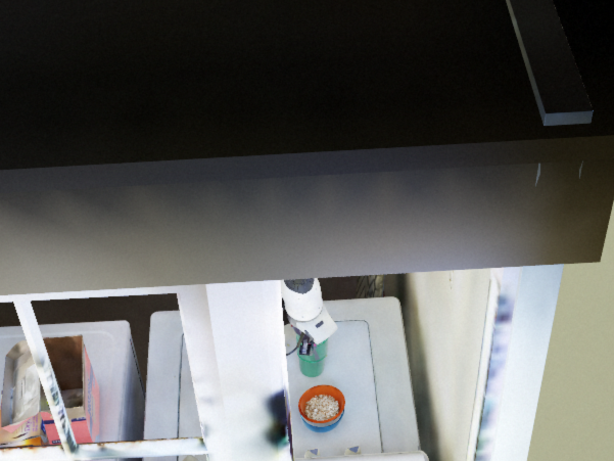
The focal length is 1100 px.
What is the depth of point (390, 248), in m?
1.55
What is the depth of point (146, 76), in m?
1.52
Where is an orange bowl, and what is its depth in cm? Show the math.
Position in the image: (304, 398)
Edge pixels: (298, 403), (345, 403)
Size in pixels = 345 - 298 = 47 px
Actual size ~ 11.5 cm
Depth = focal length * actual size / size in pixels = 1100 * 11.5 / 47 = 269.1 cm
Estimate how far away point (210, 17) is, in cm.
161.1
